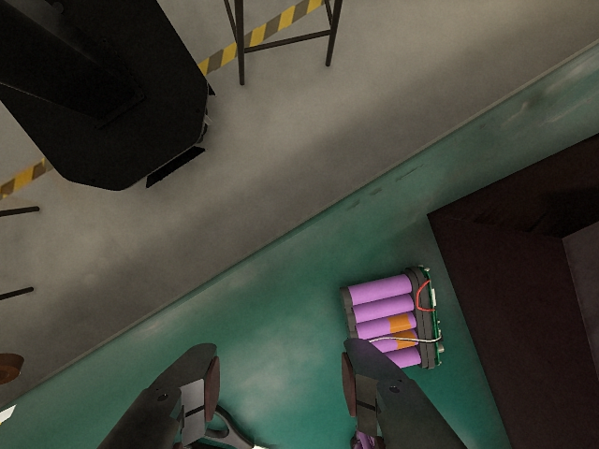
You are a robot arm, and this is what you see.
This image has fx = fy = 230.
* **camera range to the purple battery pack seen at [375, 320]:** 0.25m
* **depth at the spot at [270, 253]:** 0.24m
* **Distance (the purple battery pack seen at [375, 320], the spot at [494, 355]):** 0.13m
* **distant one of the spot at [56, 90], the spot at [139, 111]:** the spot at [139, 111]
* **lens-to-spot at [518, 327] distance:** 0.20m
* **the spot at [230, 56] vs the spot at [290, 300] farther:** the spot at [230, 56]
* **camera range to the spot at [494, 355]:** 0.25m
